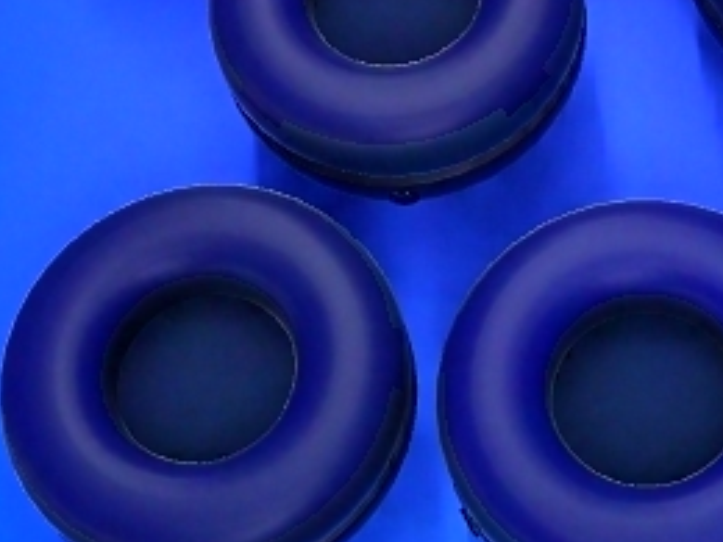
The image puts the dark blue ear cup @ <474, 20> at a depth of thirty-seven centimetres.
The camera is separated from the point at <357, 373> by thirty-four centimetres.
The point at <382, 354> is at a depth of thirty-four centimetres.
